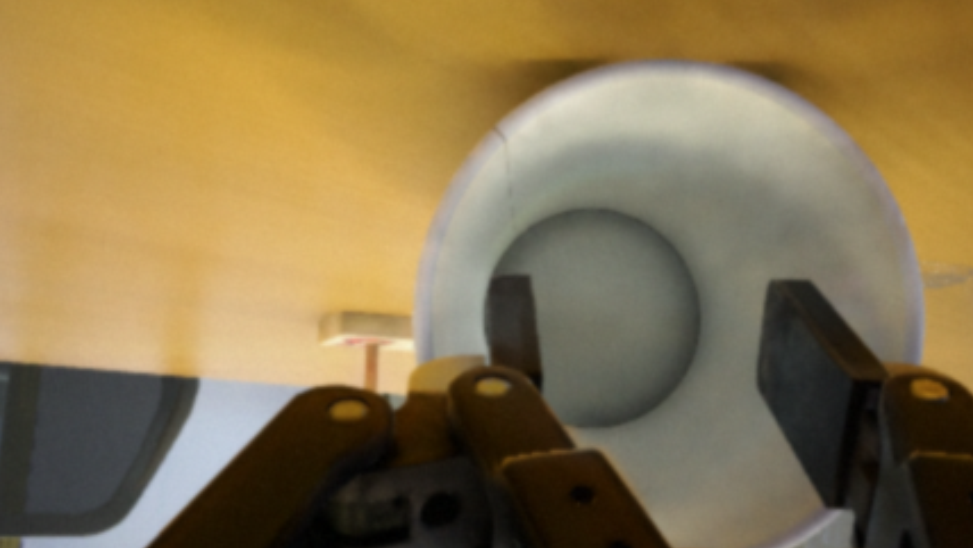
end effector aim correction toward pixel 296,121 = 7 centimeters left, 2 centimeters up.
fingertips to pixel 223,201 = 15 centimeters.
pixel 296,121 ahead of fingertips along the tool axis = 5 centimeters.
